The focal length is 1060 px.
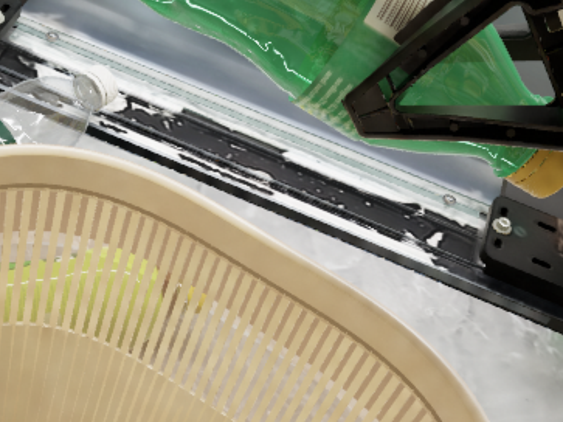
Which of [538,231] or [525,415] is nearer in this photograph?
[525,415]

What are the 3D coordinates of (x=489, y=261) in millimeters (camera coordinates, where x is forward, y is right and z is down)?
(802, 156, 38)

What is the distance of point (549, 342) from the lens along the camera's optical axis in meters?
0.794

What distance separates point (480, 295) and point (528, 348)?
0.056 m

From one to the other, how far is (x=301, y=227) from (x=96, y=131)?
0.174m

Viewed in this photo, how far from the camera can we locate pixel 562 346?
2.605 feet

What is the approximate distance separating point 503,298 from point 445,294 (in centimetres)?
4.8

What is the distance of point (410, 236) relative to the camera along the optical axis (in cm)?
82.4

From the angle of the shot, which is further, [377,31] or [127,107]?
[127,107]

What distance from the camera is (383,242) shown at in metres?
0.812

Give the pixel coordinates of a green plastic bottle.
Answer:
[298,6]

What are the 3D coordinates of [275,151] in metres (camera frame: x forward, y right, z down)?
(0.845, -0.005, -0.048)

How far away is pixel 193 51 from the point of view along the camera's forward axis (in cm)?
89.4

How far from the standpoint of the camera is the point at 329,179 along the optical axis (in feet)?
2.763

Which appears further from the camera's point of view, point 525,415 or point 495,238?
point 495,238

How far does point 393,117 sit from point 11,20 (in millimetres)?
578

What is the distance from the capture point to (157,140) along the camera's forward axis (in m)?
0.817

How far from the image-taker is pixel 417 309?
0.780 meters
